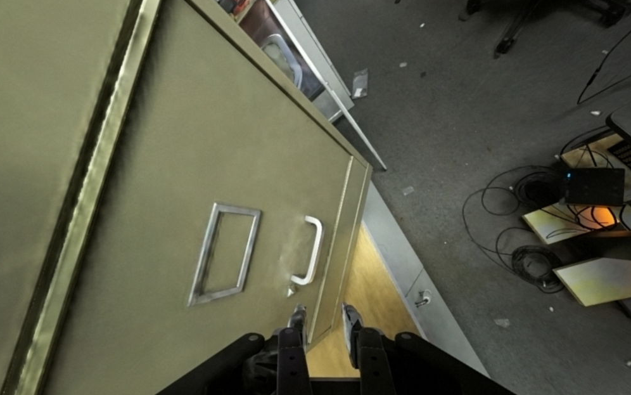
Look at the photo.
Operator: Which sits further from the lens, the point at (x=325, y=245) or the clear bag located at (x=359, y=79)?
Robot: That would be the clear bag located at (x=359, y=79).
Operator: Let me check the distance from the clear bag located at (x=359, y=79) to the point at (x=325, y=245).
Robot: Just about 1669 mm.
Operator: what is the distance from camera to the point at (x=223, y=164) minus the distance to the point at (x=311, y=380)
Robot: Estimated 93 mm.
Operator: Tell me which of the point at (x=160, y=52) and the point at (x=371, y=295) is more distant from the lens.
Robot: It would be the point at (x=371, y=295).
Operator: what depth is the point at (x=164, y=92) at
Robot: Roughly 133 mm from the viewpoint.
Operator: distance from the point at (x=371, y=295) to the point at (x=223, y=164)?
Robot: Around 408 mm, point to point.
Operator: Range to the point at (x=208, y=229)?
Robot: That's 172 mm.
Operator: Taking depth into account, what's the distance between the point at (x=164, y=92) and the point at (x=311, y=380)?
Robot: Straight line: 182 mm.
